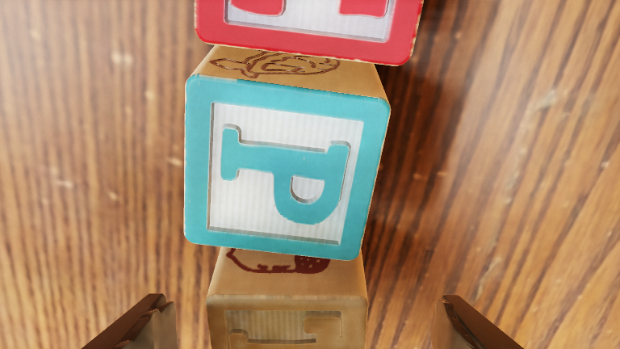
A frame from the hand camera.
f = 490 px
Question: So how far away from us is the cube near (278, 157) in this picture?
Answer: About 7.4 cm.

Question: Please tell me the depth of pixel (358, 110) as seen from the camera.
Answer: About 7.0 cm.

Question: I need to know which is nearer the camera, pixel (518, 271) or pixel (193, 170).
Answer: Pixel (193, 170).

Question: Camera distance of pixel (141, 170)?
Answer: About 11.0 cm.

